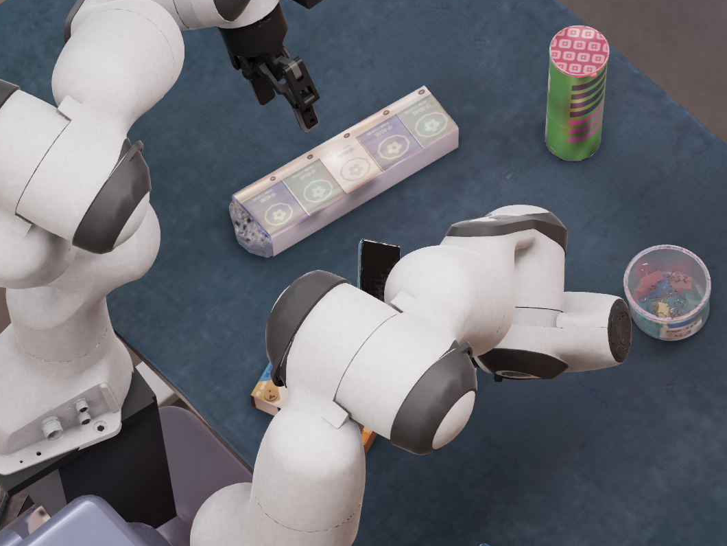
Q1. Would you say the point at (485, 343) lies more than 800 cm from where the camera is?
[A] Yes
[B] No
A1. B

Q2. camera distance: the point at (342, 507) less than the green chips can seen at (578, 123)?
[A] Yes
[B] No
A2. A

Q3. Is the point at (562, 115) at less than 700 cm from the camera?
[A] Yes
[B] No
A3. A

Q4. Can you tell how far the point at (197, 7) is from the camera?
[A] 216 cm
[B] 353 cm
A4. B

